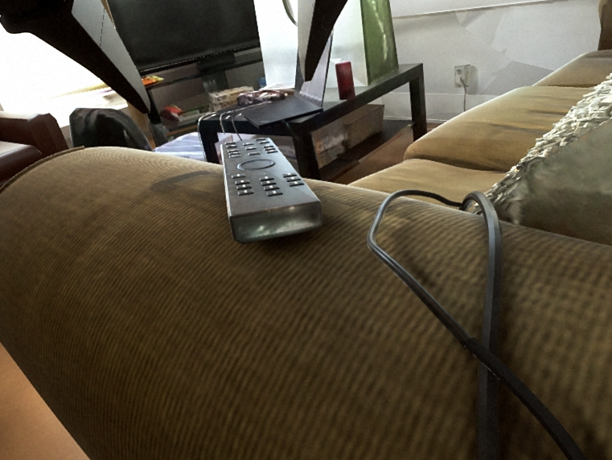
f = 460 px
Could you estimate how much farther the black remote control located at (x=253, y=178) is from the camera than the black cable located at (x=556, y=428)? No need to be exact.
6 inches.
What's the z-distance of the point at (x=270, y=287) from the camera? No need to be exact.
8 inches.
Estimate the true distance between the black cable located at (x=556, y=428) and the black remote control located at (x=253, y=178). No need to be exact.
8 inches.
Work out how far the point at (x=293, y=267) is from the camera's viewpoint. No need to be exact.
8 inches.
depth of the point at (x=446, y=218)
No need to be exact.
9 inches.
I'm checking: the point at (x=222, y=442) further than 16 inches from the camera?
No.
Between the point at (x=220, y=127) and the point at (x=420, y=315), what's closest to the camera?
The point at (x=420, y=315).
Depth reading at the point at (x=117, y=66)? No need to be exact.
9 inches.
